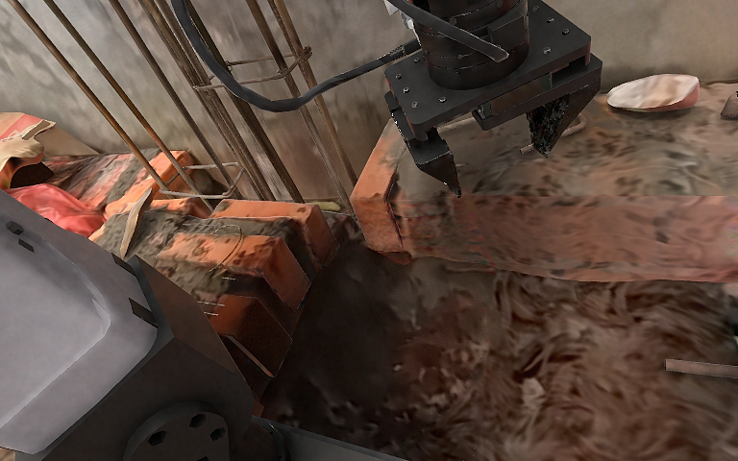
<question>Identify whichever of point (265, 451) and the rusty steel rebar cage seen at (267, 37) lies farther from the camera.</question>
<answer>rusty steel rebar cage seen at (267, 37)</answer>
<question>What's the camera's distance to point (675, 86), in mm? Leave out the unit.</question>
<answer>362</answer>
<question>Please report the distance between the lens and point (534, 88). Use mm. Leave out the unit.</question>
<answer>219</answer>
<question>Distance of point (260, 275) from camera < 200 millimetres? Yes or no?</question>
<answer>no</answer>
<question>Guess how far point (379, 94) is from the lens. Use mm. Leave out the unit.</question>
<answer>528</answer>
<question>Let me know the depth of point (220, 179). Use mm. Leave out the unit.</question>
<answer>787</answer>
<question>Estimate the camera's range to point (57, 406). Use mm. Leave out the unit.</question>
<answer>125</answer>
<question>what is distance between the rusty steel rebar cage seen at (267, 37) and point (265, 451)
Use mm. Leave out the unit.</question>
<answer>376</answer>
